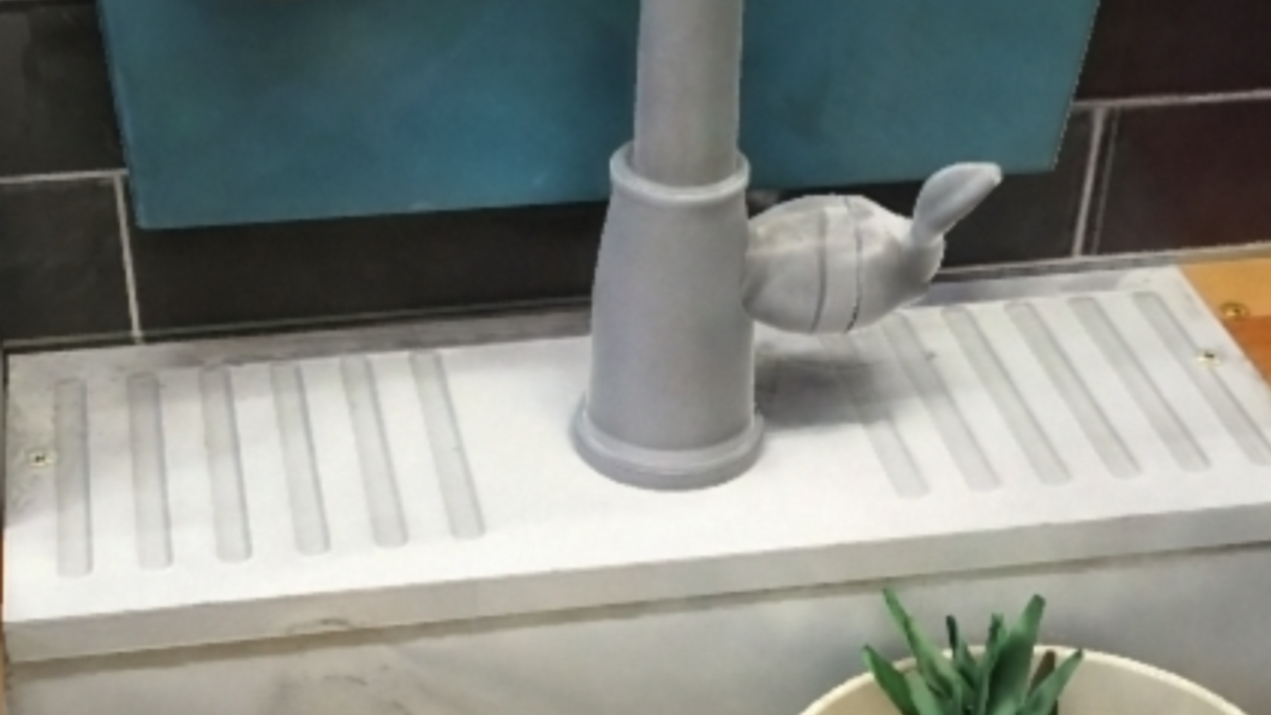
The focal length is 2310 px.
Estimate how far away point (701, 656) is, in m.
0.565
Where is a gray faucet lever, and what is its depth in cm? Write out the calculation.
Position in the image: (878, 259)
Endpoints: (862, 195), (887, 314)
Apparent size = √((887 − 862)² + (314 − 195)²) = 122 px
Actual size ≈ 2.9 cm
Depth = focal length × actual size / apparent size = 2310 × 2.9 / 122 = 54.9 cm
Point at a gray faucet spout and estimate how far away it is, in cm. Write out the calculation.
Position in the image: (683, 7)
Endpoints: (640, 40), (741, 45)
Apparent size = √((741 − 640)² + (45 − 40)²) = 101 px
Actual size ≈ 2.2 cm
Depth = focal length × actual size / apparent size = 2310 × 2.2 / 101 = 50.3 cm
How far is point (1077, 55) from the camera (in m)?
0.573
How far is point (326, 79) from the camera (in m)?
0.539
